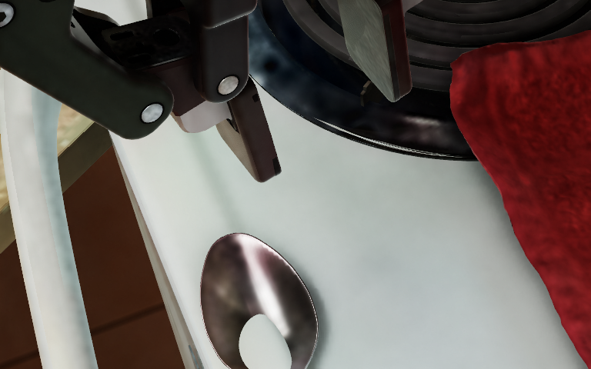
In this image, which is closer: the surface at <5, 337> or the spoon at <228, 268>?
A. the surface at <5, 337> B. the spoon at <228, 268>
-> B.
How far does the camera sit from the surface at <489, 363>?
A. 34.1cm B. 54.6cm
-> A.
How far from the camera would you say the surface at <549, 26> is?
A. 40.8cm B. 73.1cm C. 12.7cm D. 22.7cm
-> A.
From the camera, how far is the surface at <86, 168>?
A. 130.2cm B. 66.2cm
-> B.
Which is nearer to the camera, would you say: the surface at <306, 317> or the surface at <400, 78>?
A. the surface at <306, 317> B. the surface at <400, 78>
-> B.
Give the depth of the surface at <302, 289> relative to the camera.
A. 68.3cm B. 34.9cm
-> B.
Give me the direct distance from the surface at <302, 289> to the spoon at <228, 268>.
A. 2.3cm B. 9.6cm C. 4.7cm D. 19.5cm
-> A.
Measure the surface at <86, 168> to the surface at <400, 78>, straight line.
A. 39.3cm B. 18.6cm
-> A.
